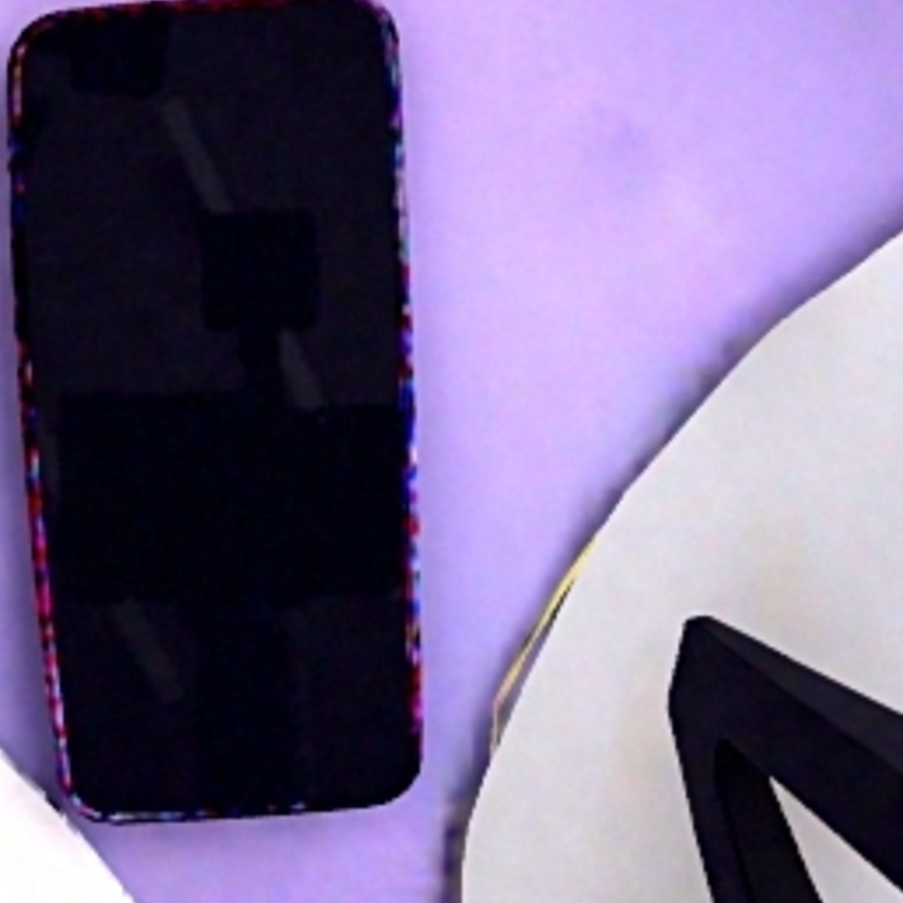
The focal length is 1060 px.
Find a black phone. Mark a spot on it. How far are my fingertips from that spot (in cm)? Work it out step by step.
Where the fingertips would meet: at (289, 687), depth ≈ 11.4 cm
Black phone: at (229, 190), depth ≈ 18.9 cm
Forward = object depth - fingertip depth = 18.9 - 11.4 = 7.5 cm
Right of the fingertips ≈ -1.2 cm
Down from the fingertips ≈ -6.6 cm
Total distance = √(forward² + right² + down²) = √(7.5² + (-1.2)² + (-6.6)²) = 10.1 cm
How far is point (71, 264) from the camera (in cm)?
18.8
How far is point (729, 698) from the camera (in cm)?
9.8
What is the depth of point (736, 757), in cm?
10.2
